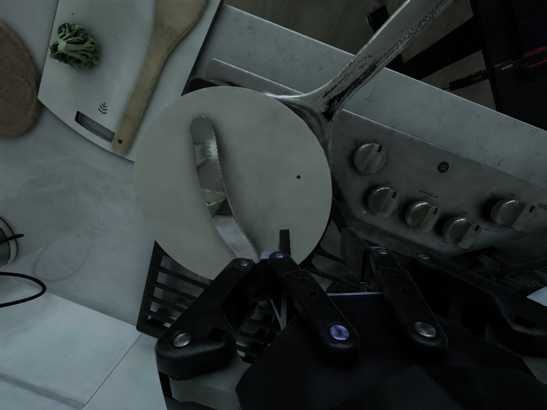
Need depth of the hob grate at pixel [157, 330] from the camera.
~45.6 centimetres
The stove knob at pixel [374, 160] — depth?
~31.5 centimetres
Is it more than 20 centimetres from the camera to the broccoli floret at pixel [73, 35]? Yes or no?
Yes
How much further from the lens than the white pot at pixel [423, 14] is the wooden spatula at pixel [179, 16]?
~15.1 centimetres
